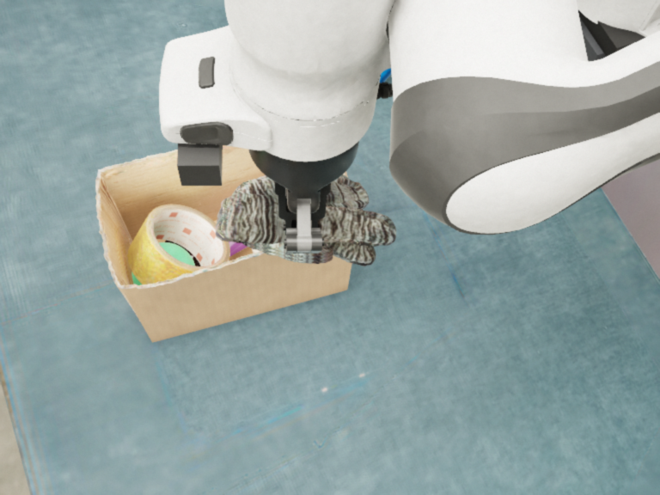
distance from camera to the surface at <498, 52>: 0.363 meters
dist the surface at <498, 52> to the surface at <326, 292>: 0.565 meters
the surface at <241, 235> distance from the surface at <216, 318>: 0.254 meters
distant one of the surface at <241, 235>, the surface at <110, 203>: the surface at <110, 203>
